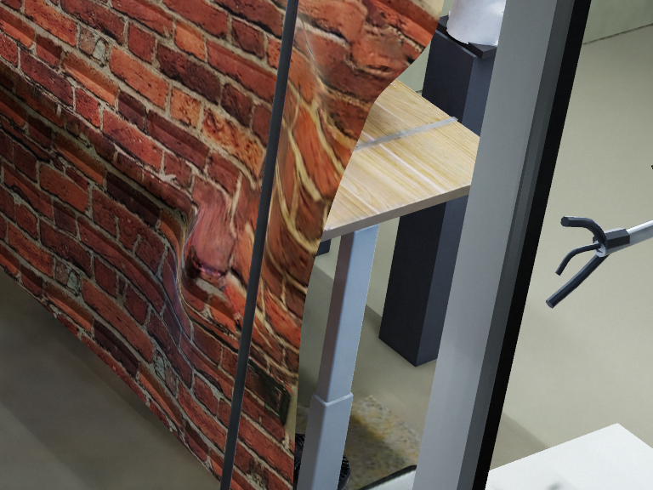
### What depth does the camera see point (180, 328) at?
15.0 ft

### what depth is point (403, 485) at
17.3 ft

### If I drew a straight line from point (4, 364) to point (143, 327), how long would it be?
2.8 ft

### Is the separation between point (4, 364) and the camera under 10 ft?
No

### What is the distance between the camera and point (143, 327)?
15.6 ft

